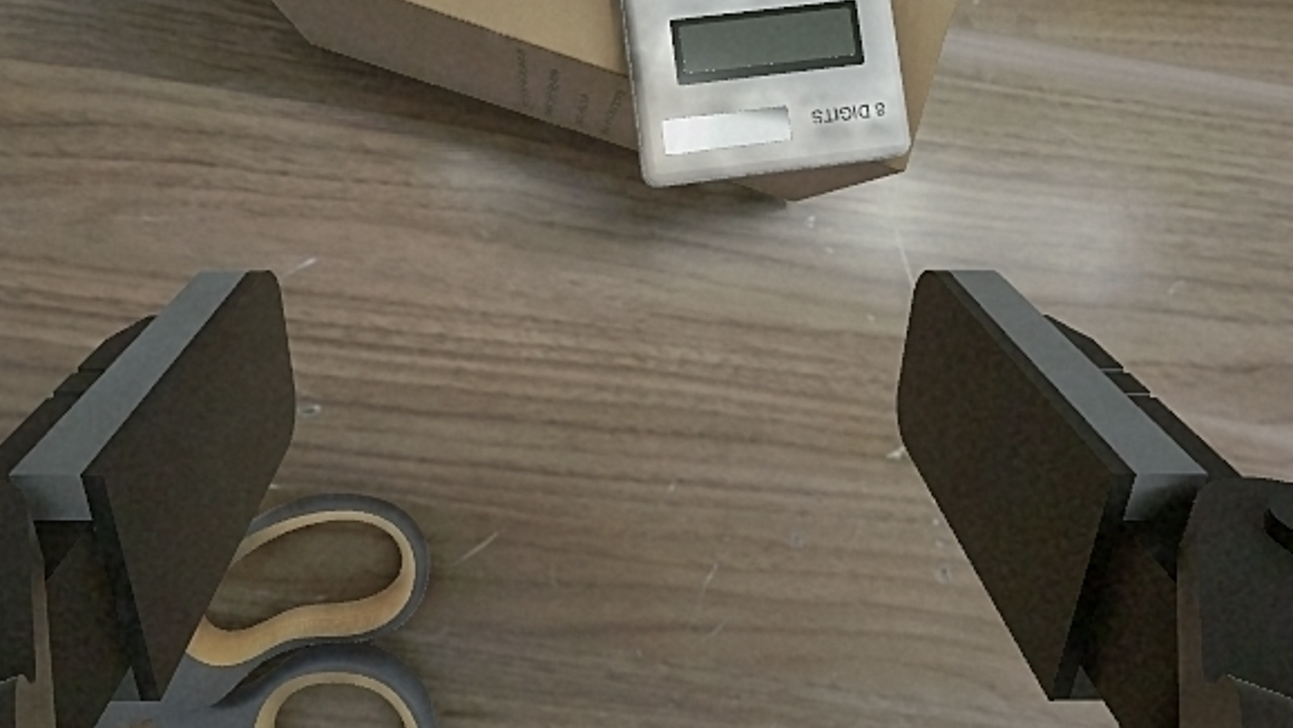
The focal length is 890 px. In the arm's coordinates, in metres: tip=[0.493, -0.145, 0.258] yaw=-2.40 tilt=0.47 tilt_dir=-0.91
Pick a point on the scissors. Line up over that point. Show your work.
Scissors: at (237, 722)
Going straight down, the gripper lands at: (564, 313)
Gap right in the image ≈ -0.089 m
Gap up in the image ≈ -0.111 m
Image right, in the arm's axes = (cos(yaw), sin(yaw)) = (cos(-2.40), sin(-2.40)) = (-0.737, -0.675)
Image up, in the arm's axes = (-sin(yaw), cos(yaw)) = (0.675, -0.737)
Move = gap right × image right + gap up × image up = -0.089 × (-0.737, -0.675) + (-0.111) × (0.675, -0.737) = (-0.009, 0.142) m
New position = tip + move = (0.493, -0.145) + (-0.009, 0.142) = (0.484, -0.003) m
Distance to move = √((-0.009)² + 0.142²) = 0.142 m
Lined up already (within 0.02 m)? 0.142 ≥ 0.02, so no
